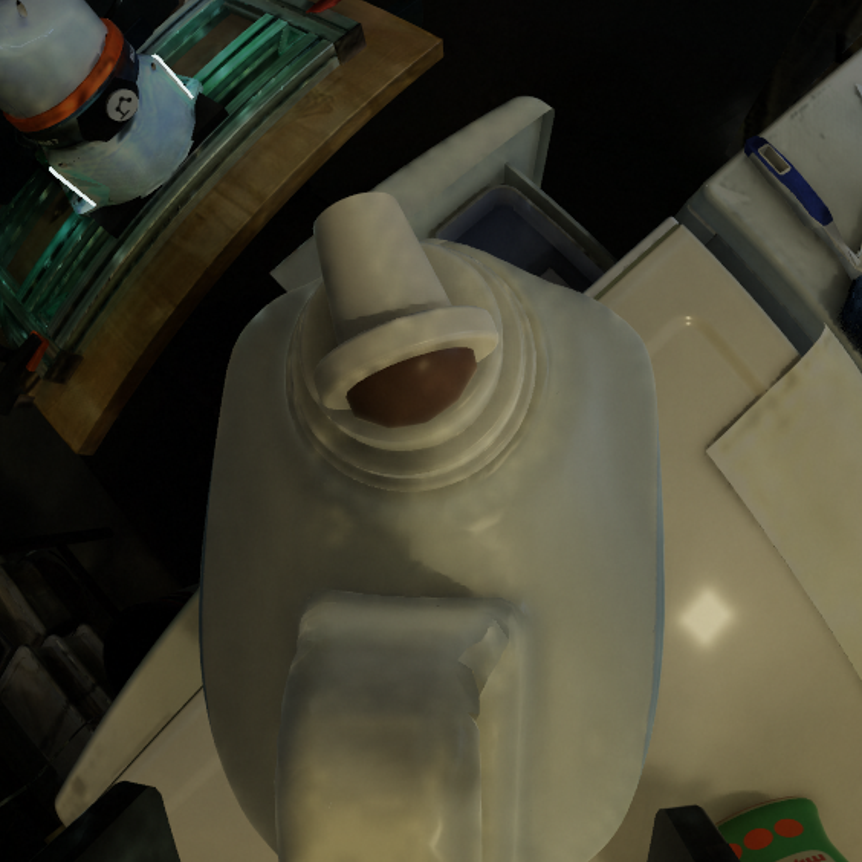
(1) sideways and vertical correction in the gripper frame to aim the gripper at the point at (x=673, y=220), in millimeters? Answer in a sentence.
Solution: To center the point at (x=673, y=220) on the tool axis, the gripper moves 142 mm to the right and 221 mm up.
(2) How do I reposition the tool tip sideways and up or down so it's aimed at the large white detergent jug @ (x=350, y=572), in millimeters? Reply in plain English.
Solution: 19 mm to the left and 31 mm up in the gripper's own frame.
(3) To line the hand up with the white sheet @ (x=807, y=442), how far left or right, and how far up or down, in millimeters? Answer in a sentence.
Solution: Adjust 229 mm to the right and 77 mm up.
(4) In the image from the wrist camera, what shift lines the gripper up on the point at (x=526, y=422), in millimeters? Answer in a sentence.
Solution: The move is 23 mm to the right and 67 mm up.
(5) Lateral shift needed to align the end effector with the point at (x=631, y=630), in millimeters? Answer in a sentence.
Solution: It's 57 mm to the right.
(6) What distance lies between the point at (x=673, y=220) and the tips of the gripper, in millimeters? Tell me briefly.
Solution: 368 mm, roughly.
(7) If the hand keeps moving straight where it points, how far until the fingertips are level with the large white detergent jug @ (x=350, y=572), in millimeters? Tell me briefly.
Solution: About 60 mm.
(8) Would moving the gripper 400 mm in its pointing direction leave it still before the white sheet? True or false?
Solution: false
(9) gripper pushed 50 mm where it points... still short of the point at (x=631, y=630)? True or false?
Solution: true
